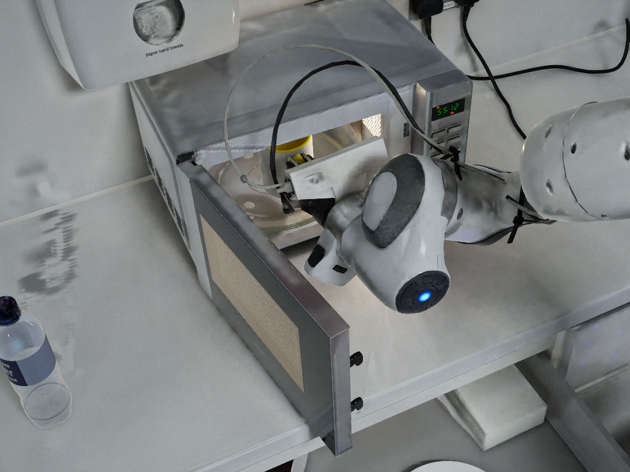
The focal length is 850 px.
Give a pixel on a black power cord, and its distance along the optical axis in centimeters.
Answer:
(521, 134), 150.9 centimeters

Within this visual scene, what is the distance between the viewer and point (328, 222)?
1072 mm

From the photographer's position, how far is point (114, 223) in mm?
1398

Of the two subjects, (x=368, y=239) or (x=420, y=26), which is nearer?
(x=368, y=239)

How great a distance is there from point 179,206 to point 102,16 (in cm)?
28.2

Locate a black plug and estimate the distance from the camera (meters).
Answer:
[419, 8], 1.466 meters

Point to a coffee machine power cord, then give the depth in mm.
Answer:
[624, 57], 1581 mm

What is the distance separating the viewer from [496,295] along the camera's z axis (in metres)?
1.25

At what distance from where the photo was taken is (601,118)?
2.388 feet

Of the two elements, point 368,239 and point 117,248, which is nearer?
point 368,239

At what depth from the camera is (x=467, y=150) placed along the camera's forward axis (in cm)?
149.2

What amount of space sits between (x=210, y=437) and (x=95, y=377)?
197 millimetres

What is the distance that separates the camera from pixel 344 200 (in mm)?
1068

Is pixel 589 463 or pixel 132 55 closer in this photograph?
pixel 132 55

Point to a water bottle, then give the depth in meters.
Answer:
(26, 369), 1.026 meters

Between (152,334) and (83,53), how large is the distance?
1.326 ft

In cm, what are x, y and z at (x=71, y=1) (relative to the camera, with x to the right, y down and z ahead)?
(-30.9, -29.8, 108.0)

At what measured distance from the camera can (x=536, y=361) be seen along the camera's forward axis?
1.33 meters

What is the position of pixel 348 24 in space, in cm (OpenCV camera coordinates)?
(5.2, -33.0, 132.8)

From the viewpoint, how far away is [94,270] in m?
1.32

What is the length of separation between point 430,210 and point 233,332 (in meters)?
0.41
